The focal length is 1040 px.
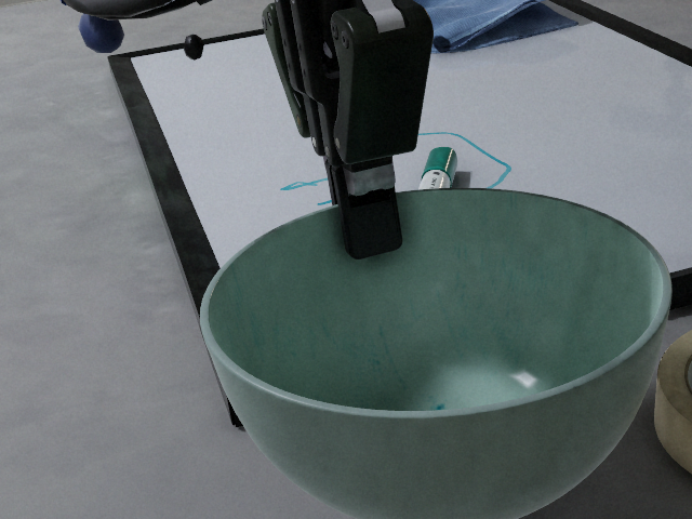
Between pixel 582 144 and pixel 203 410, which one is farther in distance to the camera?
pixel 582 144

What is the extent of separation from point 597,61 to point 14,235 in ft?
1.504

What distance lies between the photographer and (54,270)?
629 mm

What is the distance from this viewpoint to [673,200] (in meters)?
0.593

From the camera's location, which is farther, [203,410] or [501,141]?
[501,141]

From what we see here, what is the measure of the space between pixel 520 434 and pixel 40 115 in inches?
27.68

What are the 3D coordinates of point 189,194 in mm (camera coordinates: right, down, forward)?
(-101, -42, 671)

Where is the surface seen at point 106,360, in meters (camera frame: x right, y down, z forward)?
(-0.123, 0.052, 0.535)

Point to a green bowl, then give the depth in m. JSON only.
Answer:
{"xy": [377, 396], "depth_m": 0.396}

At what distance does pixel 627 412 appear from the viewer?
30.2 cm

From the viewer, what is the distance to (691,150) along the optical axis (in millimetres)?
651

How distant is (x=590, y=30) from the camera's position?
88.8 centimetres

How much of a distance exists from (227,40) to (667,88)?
0.421m

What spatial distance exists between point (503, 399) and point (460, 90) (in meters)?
0.442

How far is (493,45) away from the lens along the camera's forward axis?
87.8 centimetres

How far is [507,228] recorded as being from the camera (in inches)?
15.63

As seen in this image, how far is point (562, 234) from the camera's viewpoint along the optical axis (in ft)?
1.256

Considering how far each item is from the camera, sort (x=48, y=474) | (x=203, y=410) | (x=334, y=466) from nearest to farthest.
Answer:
(x=334, y=466) < (x=48, y=474) < (x=203, y=410)
